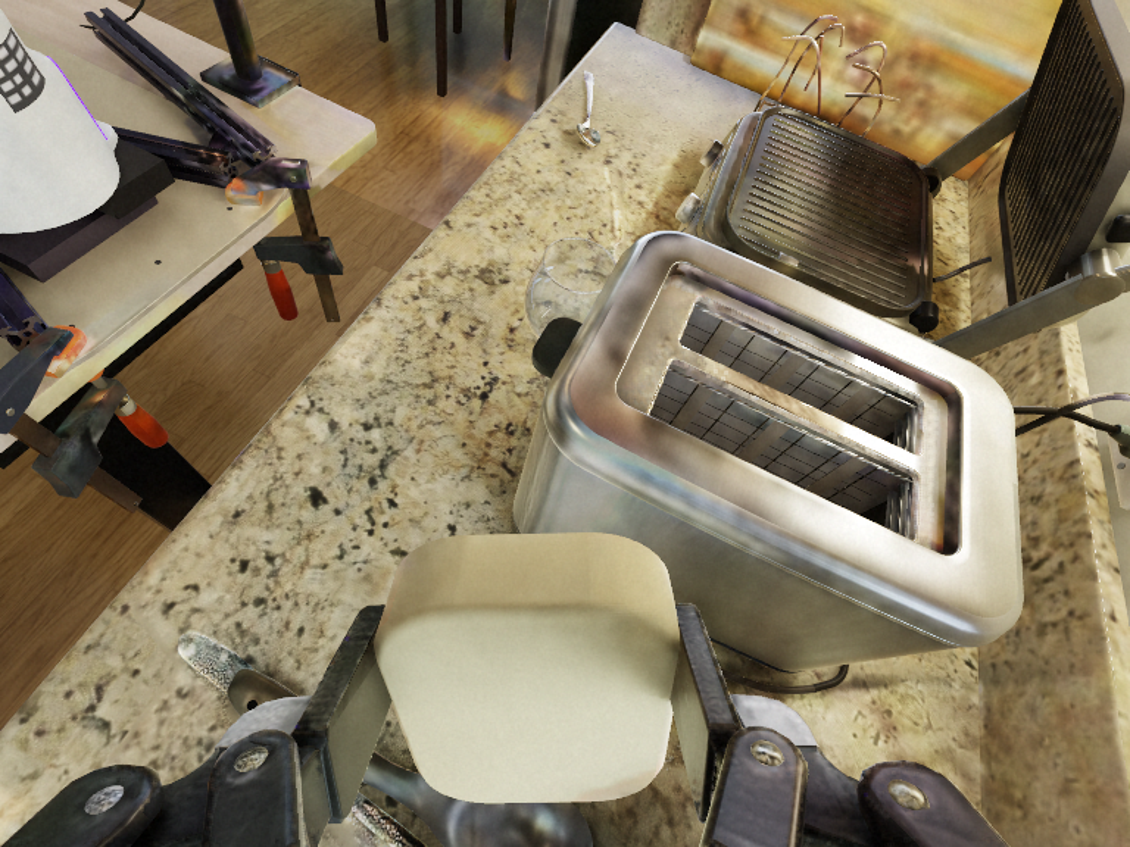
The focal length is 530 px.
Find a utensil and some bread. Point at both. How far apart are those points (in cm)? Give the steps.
Utensil: pixel (214, 653), depth ≈ 35.1 cm
Bread: pixel (503, 719), depth ≈ 12.6 cm
Offset in the image plane ≈ 23.2 cm
Depth offset = 35.1 - 12.6 = 22.5 cm
Distance = √(offset in the image plane² + depth offset²) = √(23.2² + 22.5²) = 32.3 cm
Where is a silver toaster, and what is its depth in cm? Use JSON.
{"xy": [782, 427], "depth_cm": 31.8}
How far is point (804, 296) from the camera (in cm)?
33.5
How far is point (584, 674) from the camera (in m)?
0.115
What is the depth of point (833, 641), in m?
0.312
